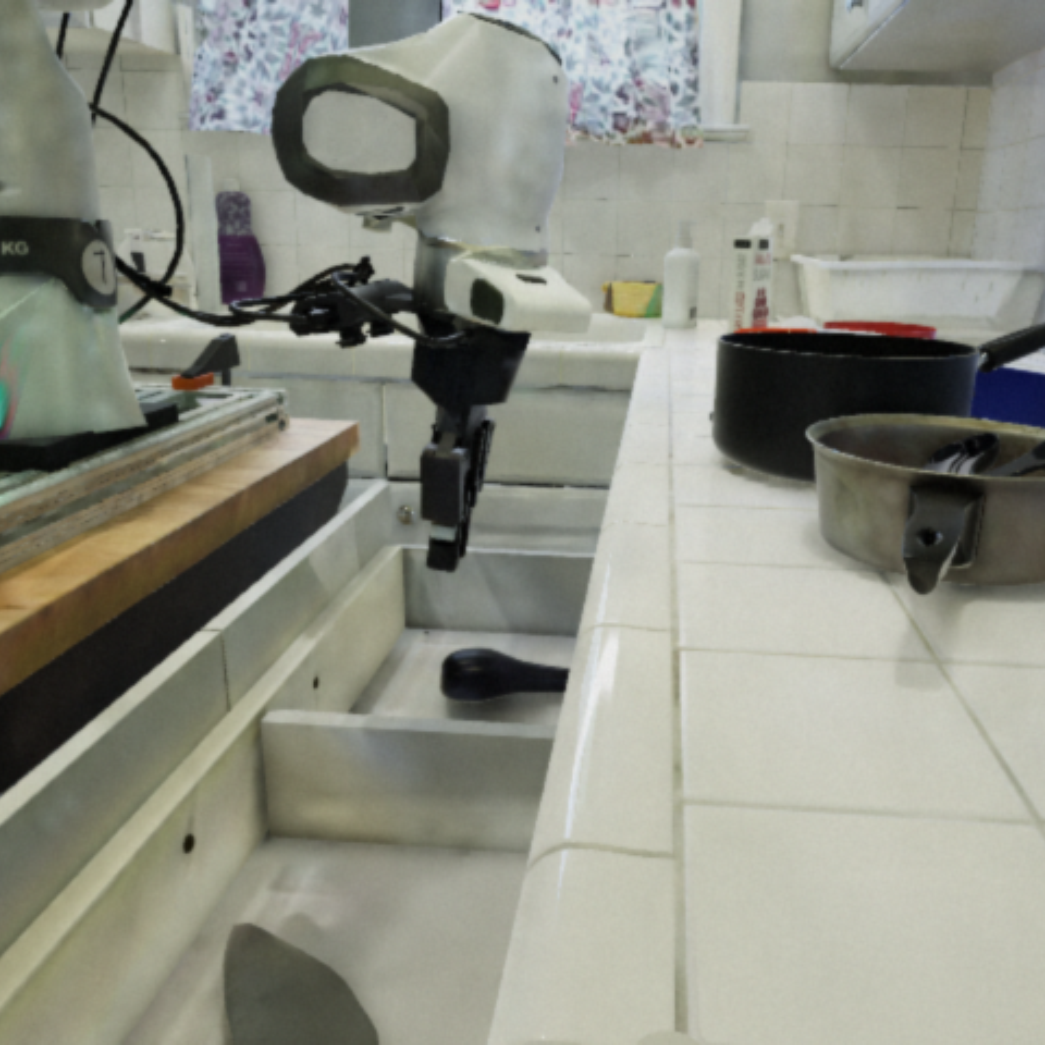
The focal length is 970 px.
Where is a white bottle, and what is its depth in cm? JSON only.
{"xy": [682, 288], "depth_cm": 173.4}
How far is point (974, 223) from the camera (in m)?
1.924
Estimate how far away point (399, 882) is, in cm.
53.1
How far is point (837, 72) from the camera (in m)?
1.874
